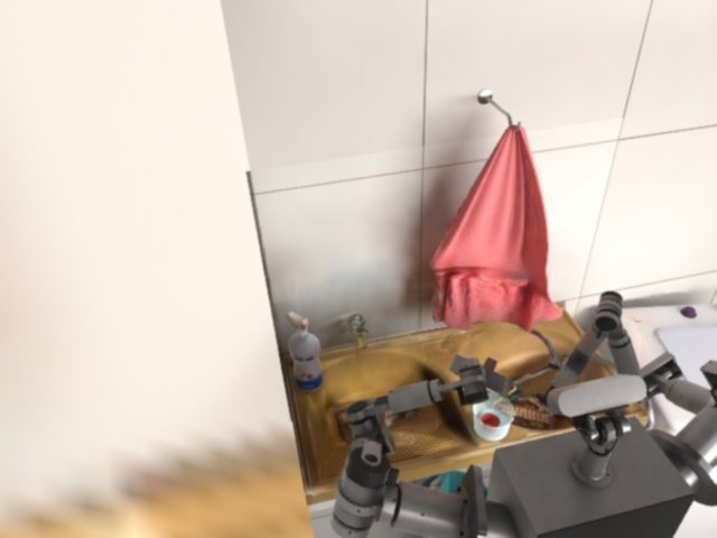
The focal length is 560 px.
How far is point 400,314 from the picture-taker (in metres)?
1.784

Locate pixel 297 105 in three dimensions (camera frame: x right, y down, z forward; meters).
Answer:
(-0.143, -0.382, 1.322)

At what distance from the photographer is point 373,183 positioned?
4.883 feet

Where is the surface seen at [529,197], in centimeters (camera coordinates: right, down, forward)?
(42.6, -17.7, 140.7)

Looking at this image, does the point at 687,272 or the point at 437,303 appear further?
the point at 687,272

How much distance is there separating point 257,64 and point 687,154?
1278 mm

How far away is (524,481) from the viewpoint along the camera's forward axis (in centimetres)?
98.0

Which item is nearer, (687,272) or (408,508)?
(408,508)

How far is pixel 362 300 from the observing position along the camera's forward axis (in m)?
1.715

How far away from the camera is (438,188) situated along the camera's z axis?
1.545 m

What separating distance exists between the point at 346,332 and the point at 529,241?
62.6 centimetres

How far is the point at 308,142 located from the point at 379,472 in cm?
79.1

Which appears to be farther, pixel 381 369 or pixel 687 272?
pixel 687 272

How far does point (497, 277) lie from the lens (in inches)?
60.98

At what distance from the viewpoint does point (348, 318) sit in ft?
5.712

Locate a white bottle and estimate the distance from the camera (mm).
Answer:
[314,378], 1665 mm

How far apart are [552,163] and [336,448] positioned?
40.65 inches

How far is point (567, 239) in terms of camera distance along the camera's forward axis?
1.763 m

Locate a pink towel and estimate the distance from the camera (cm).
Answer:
[511, 270], 158.5 cm
